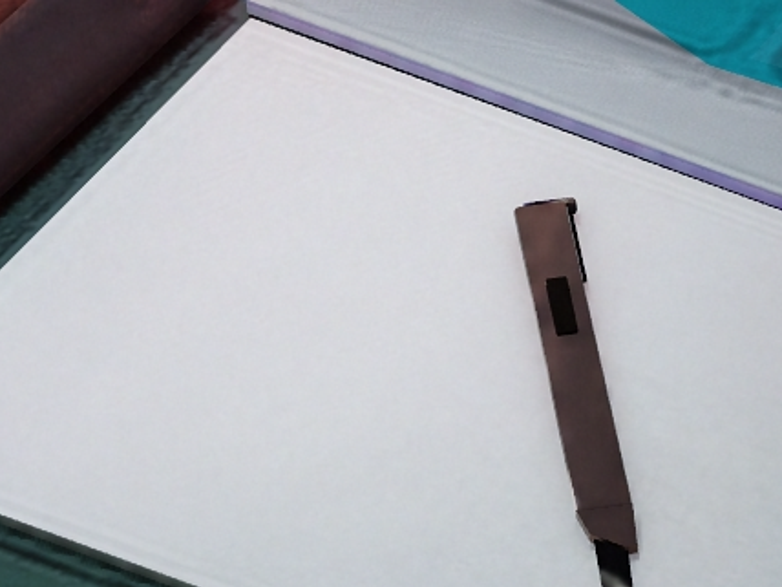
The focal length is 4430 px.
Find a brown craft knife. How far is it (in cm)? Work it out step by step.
Position in the image: (585, 392)
Opposite edges: (557, 423), (611, 413)
Size in pixels = √((611 − 557)² + (423 − 413)²) = 55 px
Actual size ≈ 1.4 cm
Depth = focal length × actual size / size in pixels = 4430 × 1.4 / 55 = 112.8 cm
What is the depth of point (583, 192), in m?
1.206
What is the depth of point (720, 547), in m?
1.099
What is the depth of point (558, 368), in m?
1.145
